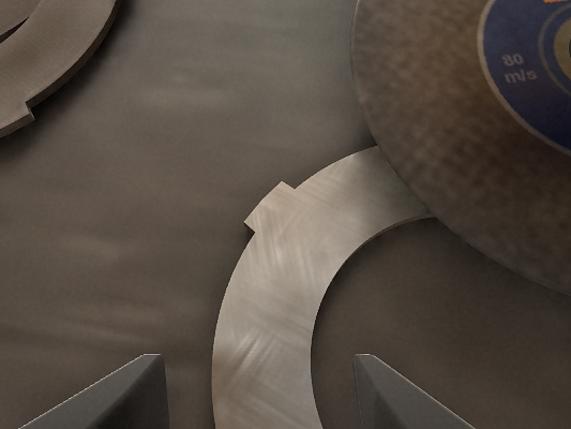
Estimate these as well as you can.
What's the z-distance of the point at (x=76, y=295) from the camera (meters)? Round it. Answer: 0.10m from the camera.
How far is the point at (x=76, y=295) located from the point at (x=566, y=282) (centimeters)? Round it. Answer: ~9cm
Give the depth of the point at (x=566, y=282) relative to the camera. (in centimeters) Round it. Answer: I'd say 8cm.
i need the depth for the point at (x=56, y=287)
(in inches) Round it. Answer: Roughly 4in.
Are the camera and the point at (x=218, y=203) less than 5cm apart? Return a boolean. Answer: False
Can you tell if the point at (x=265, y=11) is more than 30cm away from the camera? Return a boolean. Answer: False
